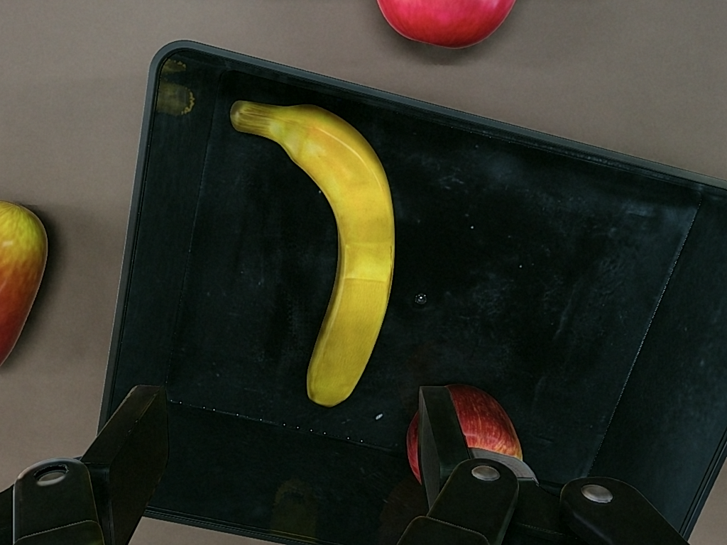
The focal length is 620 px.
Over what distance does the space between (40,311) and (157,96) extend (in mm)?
206

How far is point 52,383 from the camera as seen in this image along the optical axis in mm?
423

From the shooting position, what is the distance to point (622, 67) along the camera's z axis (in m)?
0.369

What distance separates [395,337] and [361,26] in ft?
0.637

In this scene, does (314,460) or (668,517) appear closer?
(668,517)

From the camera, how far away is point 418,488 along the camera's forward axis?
16.00 inches

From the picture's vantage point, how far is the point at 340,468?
405 millimetres

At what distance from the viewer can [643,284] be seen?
0.406m

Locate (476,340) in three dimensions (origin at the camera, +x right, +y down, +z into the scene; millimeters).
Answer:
(75, 46, 415)

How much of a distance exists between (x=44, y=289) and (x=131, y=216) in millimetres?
159

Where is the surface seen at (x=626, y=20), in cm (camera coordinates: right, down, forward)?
(15.3, -14.6, 36.1)

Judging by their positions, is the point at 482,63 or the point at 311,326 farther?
the point at 311,326

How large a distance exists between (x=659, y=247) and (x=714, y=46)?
0.401ft

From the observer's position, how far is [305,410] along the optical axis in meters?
0.429

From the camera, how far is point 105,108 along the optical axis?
1.216ft

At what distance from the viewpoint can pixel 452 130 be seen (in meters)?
0.376
